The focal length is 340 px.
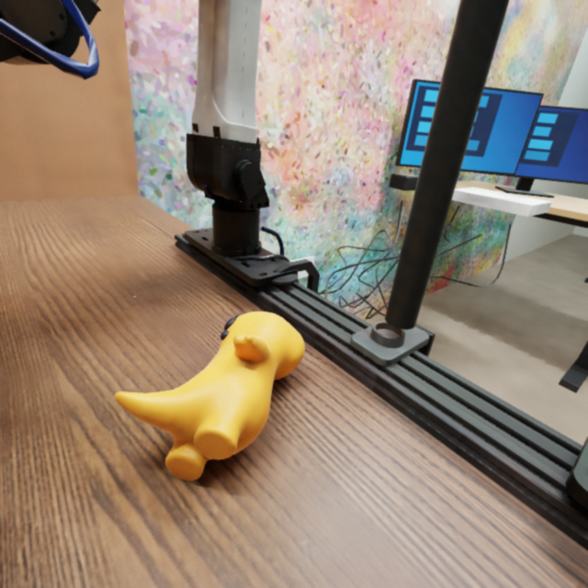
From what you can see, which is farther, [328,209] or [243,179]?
[328,209]

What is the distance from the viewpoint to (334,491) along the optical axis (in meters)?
0.21

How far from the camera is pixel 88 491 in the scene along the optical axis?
0.19 metres

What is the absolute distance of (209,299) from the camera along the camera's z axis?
0.41 m

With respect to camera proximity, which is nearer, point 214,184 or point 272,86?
point 214,184

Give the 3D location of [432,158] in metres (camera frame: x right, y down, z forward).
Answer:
(0.096, -0.094, 0.233)

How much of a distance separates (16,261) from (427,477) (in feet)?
1.81

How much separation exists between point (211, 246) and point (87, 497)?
1.029 feet

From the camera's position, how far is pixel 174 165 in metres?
0.92

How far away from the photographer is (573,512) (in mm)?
188

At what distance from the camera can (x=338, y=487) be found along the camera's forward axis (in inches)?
8.19

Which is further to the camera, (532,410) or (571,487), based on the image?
(532,410)

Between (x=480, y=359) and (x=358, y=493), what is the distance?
1720 mm

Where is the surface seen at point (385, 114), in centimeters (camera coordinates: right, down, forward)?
(37.1, -72.9, 136.1)

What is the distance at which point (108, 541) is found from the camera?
0.563 feet

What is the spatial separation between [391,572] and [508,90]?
169.2 cm

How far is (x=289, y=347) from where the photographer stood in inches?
10.30
